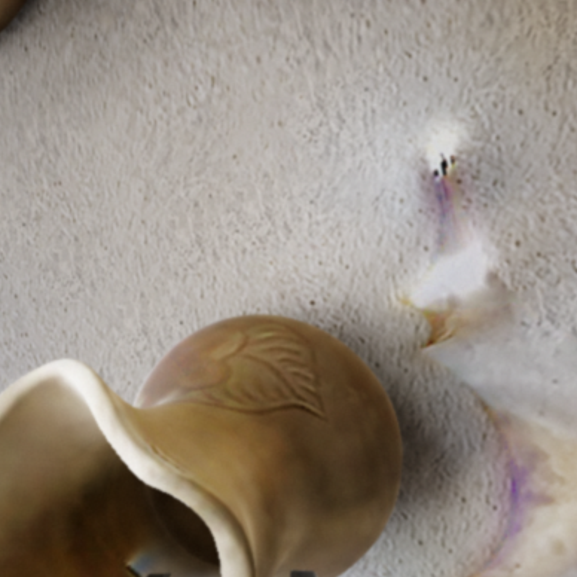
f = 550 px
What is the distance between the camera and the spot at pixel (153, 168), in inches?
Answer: 17.0 inches.
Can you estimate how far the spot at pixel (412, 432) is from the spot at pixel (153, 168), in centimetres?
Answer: 27.2 centimetres.
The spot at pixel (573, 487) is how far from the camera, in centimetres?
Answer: 33.7 centimetres.
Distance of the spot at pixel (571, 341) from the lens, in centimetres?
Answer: 34.4 centimetres.
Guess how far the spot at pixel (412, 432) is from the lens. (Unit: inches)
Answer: 14.4 inches.
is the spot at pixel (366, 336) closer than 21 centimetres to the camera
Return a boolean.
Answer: False
